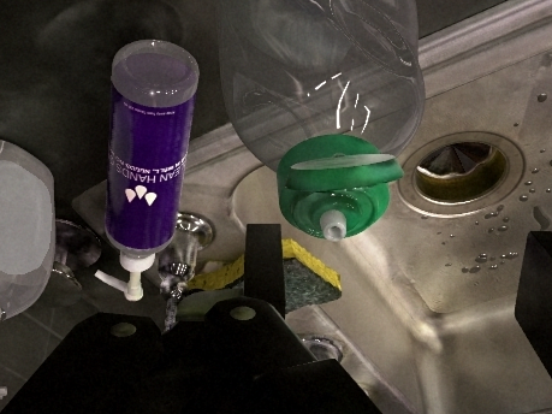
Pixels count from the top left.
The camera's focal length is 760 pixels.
What's the depth to the clear dish soap bottle at pixel (318, 80), in centimetres? Roughly is fine. Tell me briefly.

20 cm or so.

Ranking the purple bottle at pixel (165, 107) and pixel (496, 365) by distance from the camera, which comes out farther? Tell me briefly.

I'd go with pixel (496, 365).

From this vantage point, how far off is the clear soap dispenser at pixel (5, 217), in centimetres? Roughly is fine. Tell me briefly.

Close to 45 cm.

Out of pixel (150, 132) and pixel (16, 368), which is closer in? Tell me briefly.

It's pixel (150, 132).

